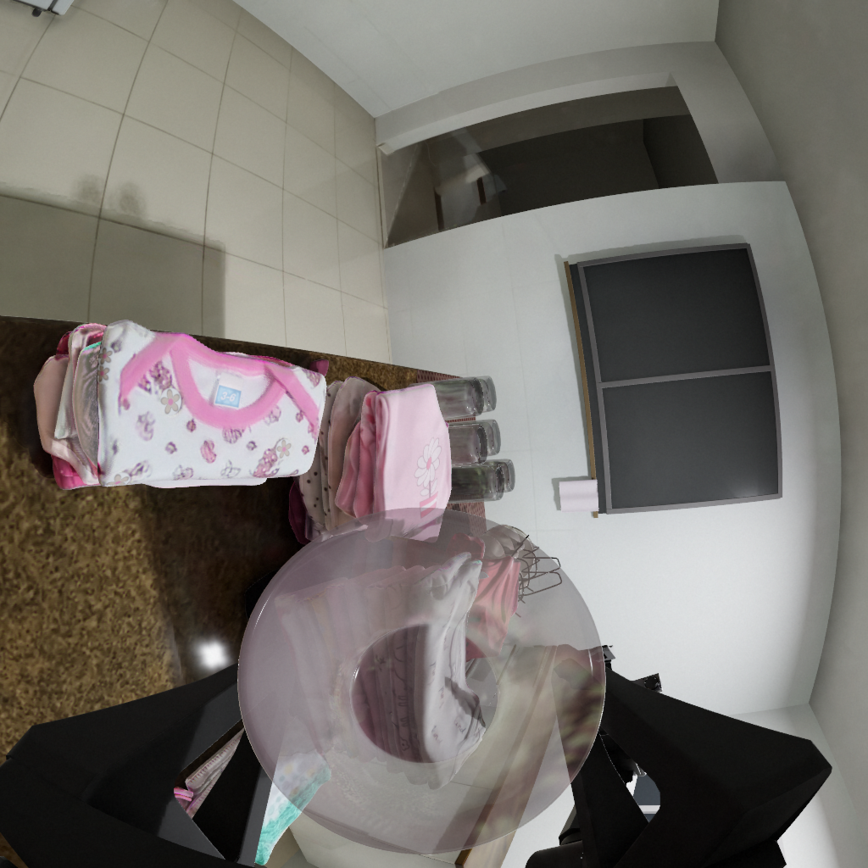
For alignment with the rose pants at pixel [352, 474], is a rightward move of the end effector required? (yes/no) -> no
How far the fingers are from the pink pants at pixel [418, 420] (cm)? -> roughly 34.0 centimetres
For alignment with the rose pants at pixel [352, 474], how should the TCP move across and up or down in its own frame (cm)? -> It's 7.8 centimetres left and 4.0 centimetres down in the gripper's frame.
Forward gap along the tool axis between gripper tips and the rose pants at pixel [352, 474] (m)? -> Roughly 0.313 metres ahead of the tips.
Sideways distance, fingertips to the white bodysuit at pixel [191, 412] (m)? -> My estimate is 0.156 metres left.
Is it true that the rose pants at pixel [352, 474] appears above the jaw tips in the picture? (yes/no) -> Yes.
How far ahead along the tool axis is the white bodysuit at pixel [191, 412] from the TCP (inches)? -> Close to 6.3 inches.
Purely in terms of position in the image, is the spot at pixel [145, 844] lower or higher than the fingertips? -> In the image, the spot at pixel [145, 844] appears lower than the fingertips.
